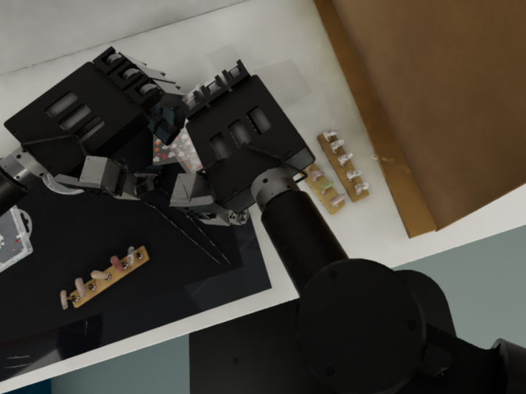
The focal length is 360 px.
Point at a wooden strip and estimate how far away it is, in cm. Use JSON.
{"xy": [346, 175], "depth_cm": 51.8}
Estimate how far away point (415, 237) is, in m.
0.484
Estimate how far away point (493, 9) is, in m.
0.247
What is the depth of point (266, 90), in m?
0.387
